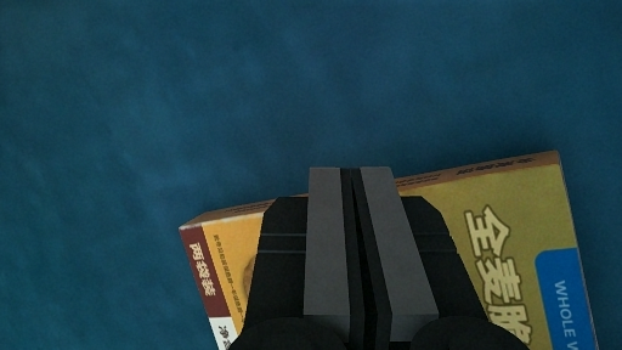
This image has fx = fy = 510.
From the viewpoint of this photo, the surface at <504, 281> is 0.168 meters away.
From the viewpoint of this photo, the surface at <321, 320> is 0.055 meters away.
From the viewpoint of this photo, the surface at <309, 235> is 0.067 meters away.
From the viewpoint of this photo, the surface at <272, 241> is 0.073 meters away.
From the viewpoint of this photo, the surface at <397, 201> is 0.075 meters away.
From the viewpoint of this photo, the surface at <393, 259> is 0.063 meters away.
